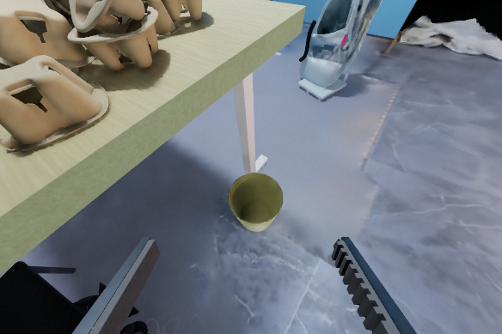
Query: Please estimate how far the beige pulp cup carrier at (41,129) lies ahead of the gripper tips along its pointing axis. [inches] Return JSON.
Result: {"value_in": 4.6}
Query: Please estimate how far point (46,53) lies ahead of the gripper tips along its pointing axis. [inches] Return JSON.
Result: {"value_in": 8.1}
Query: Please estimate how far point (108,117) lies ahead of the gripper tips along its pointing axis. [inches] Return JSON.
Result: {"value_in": 5.7}
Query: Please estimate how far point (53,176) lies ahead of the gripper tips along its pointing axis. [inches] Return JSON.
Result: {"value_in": 3.0}
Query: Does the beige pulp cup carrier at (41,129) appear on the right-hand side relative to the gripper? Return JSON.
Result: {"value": false}
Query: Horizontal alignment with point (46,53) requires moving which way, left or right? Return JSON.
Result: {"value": "left"}
